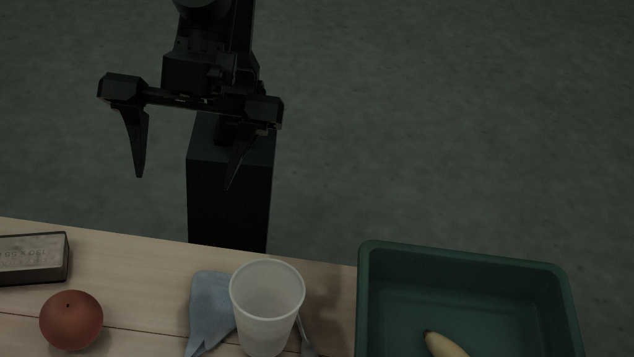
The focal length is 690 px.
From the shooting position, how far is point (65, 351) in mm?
838

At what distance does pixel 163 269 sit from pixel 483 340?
17.30 inches

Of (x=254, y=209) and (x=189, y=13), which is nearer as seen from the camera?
(x=189, y=13)

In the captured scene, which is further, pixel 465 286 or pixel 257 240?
pixel 257 240

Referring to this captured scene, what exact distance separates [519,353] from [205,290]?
418 millimetres

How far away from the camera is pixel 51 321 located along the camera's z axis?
0.796 meters

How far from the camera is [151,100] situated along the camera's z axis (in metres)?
0.715

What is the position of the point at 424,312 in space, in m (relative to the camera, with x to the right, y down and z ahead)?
(0.145, 0.181, 0.932)

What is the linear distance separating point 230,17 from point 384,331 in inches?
17.66

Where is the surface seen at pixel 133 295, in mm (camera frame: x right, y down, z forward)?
(-241, 153, 907)

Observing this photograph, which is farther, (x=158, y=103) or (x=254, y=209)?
(x=254, y=209)

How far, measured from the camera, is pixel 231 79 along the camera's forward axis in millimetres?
653

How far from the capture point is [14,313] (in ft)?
2.850

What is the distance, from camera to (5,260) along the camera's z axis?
0.884 m

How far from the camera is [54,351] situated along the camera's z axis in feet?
2.747

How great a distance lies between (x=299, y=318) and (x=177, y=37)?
0.399 m

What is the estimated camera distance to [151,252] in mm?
961
